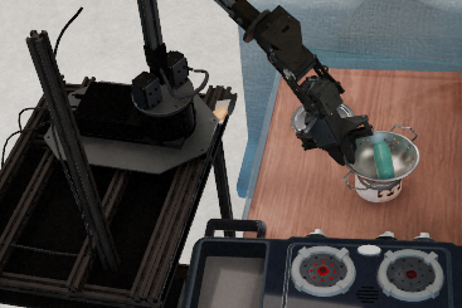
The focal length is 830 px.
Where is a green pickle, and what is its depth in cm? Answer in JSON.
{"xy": [383, 156], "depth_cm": 113.0}
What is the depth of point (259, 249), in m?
1.132
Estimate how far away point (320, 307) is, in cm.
104.0
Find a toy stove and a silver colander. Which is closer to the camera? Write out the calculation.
Toy stove: pixel (407, 292), depth ≈ 102.7 cm
Silver colander: pixel (407, 157), depth ≈ 113.8 cm
Depths: 102.7 < 113.8
Closer: toy stove
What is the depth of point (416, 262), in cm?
106.2
